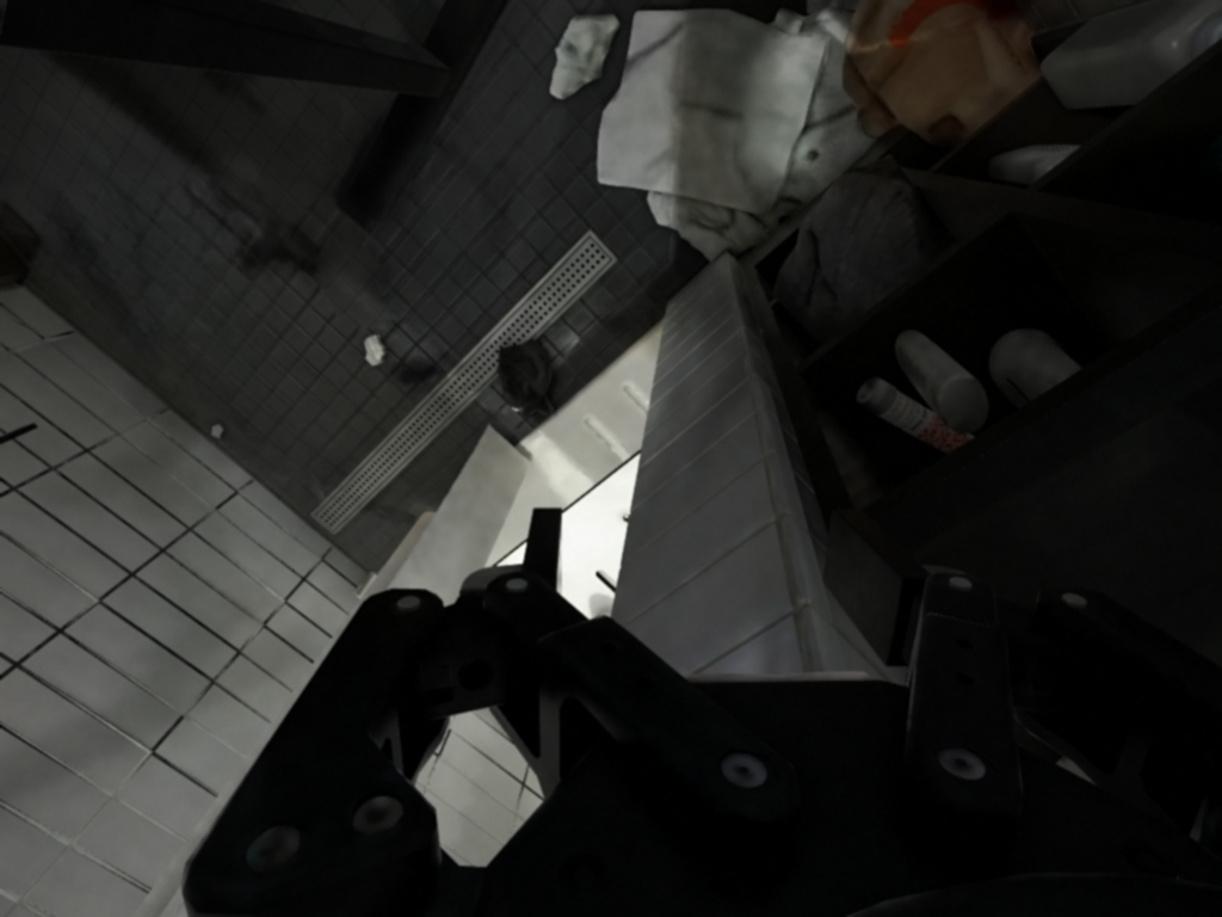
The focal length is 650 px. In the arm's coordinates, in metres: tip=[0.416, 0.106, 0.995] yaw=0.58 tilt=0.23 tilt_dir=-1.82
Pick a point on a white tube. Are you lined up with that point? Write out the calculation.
White tube: pixel (942, 382)
Spot straight below the gripper: (696, 198)
Gap right in the picture: about 0.169 m
Gap up in the picture: about -0.046 m
Picture right, in the arm's axes = (cos(yaw), sin(yaw)) = (cos(0.58), sin(0.58)) = (0.836, 0.548)
Picture up, in the arm's axes = (-sin(yaw), cos(yaw)) = (-0.548, 0.836)
Move = gap right * picture right + gap up * picture up = 0.169 * (0.836, 0.548) + (-0.046) * (-0.548, 0.836) = (0.166, 0.054) m
Goal = tip + move = (0.416, 0.106) + (0.166, 0.054) = (0.582, 0.160) m
Length of the move = sqrt(0.166^2 + 0.054^2) = 0.175 m
Lined up (within 0.02 m)? 0.175 >= 0.02, so no
